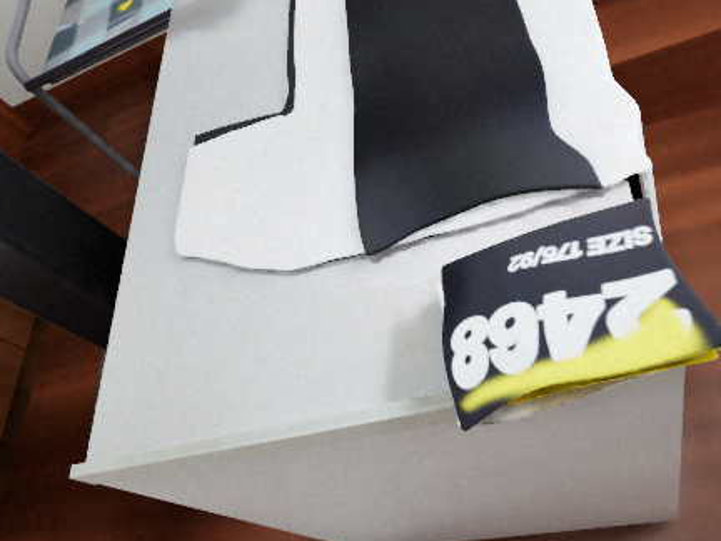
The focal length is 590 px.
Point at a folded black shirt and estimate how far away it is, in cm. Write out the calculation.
Position in the image: (554, 281)
Edges: (442, 348), (680, 272)
Apparent size = √((680 - 442)² + (348 - 272)²) = 250 px
Physical size ≈ 16.5 cm
Depth = focal length · physical size / apparent size = 590 · 16.5 / 250 = 38.9 cm
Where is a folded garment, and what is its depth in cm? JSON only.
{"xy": [503, 414], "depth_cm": 41.7}
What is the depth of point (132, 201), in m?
2.12
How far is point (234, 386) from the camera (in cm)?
59.3
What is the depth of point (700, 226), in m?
1.19
